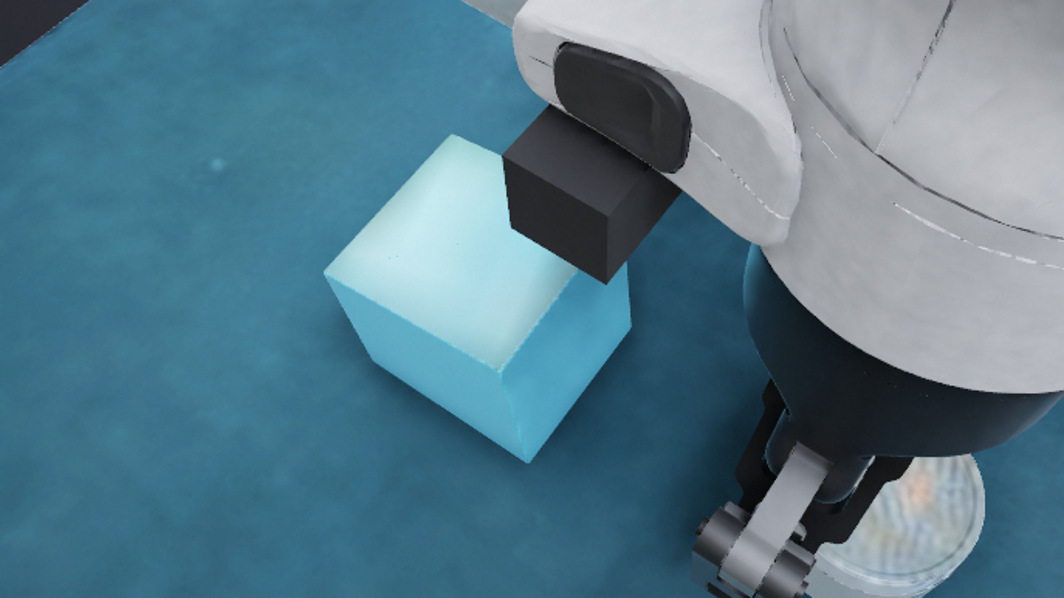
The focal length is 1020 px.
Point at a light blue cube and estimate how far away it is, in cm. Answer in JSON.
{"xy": [516, 309], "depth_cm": 31.4}
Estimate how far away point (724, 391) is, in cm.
38.0
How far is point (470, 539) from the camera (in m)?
0.35
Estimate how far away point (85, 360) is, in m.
0.38
